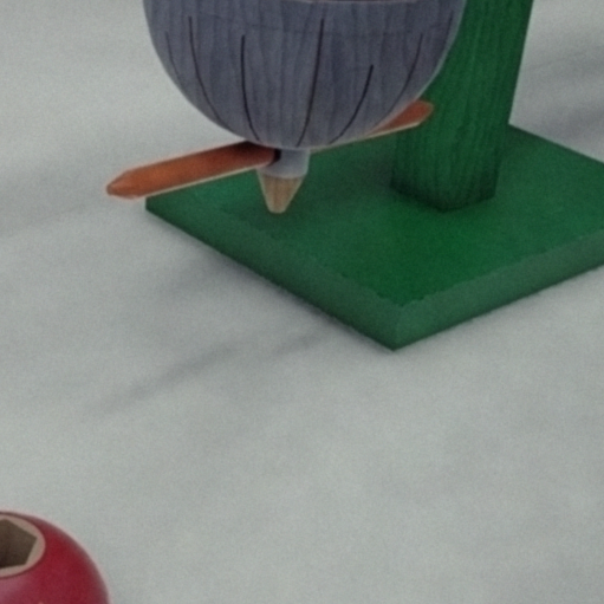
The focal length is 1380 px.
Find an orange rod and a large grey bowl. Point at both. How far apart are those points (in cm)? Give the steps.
Orange rod: at (164, 173), depth: about 32.1 cm
Large grey bowl: at (377, 24), depth: about 29.4 cm
Gap in the image plane: about 5.3 cm
Depth gap = 32.1 - 29.4 = 2.7 cm
Distance = sqrt(gap in the image plane^2 + depth gap^2) = sqrt(5.3^2 + 2.7^2) = 5.9 cm
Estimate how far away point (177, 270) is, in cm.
45.3
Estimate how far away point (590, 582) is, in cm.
33.1
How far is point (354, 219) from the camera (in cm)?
45.6
